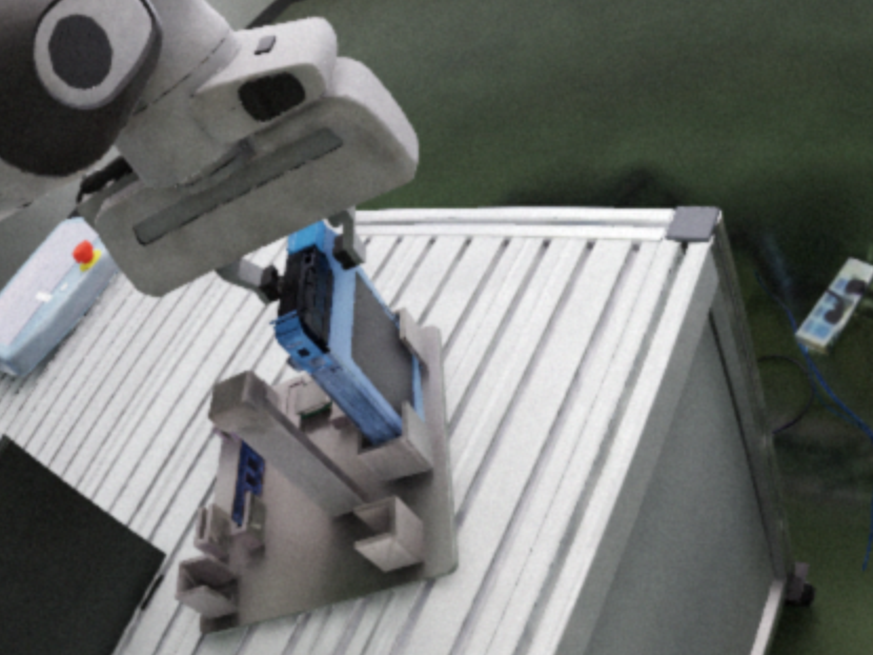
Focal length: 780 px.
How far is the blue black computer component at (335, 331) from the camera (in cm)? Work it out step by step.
Physical size ≈ 13.4 cm
Endpoints: (286, 257), (401, 430)
Size in the image = √((401 − 286)² + (430 − 257)²) = 208 px
Depth = focal length × physical size / size in the image = 780 × 13.4 / 208 = 50.2 cm
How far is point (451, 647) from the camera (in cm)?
44.0
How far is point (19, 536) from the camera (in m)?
0.458
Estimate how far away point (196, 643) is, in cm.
50.8
